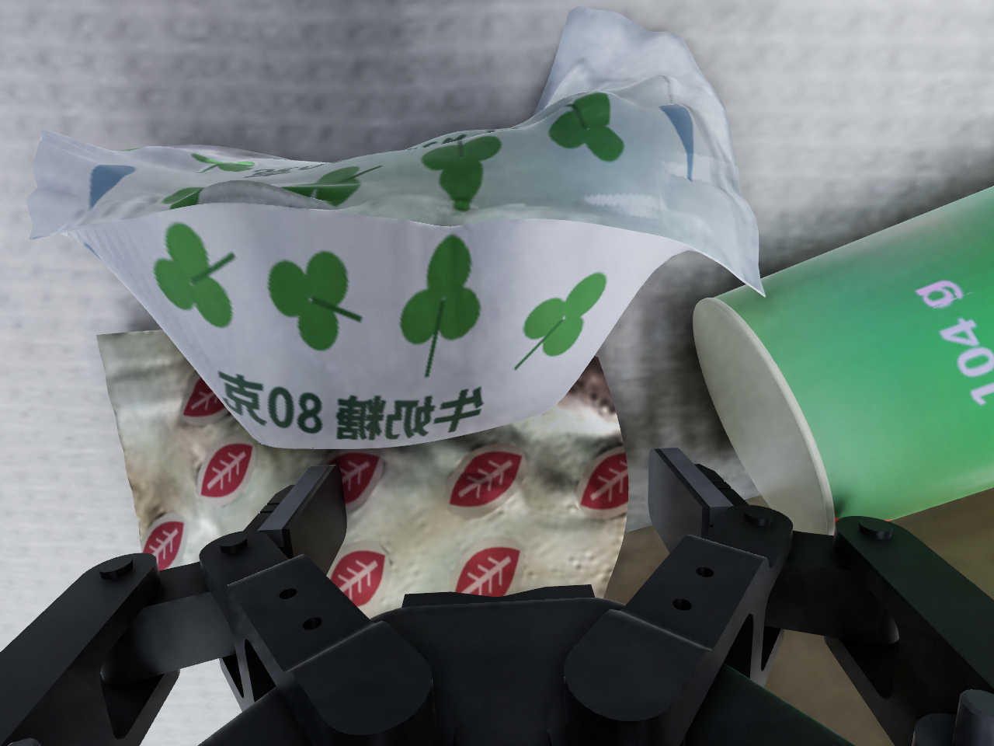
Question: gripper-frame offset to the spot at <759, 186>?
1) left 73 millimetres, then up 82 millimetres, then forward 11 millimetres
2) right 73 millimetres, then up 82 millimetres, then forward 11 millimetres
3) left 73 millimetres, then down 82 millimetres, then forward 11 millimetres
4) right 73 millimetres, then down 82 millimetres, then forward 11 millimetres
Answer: 2

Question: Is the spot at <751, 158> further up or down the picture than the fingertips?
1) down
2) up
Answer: 2

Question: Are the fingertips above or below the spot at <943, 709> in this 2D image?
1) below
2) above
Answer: 2

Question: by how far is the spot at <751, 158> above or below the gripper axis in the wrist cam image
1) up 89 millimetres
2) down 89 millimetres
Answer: 1

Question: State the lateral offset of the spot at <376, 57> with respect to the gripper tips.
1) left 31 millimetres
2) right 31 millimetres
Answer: 1

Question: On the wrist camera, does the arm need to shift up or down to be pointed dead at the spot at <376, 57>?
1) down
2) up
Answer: 2

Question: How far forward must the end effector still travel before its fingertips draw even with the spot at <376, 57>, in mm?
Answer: 8 millimetres

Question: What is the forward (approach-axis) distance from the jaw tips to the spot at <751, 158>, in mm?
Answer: 10 millimetres

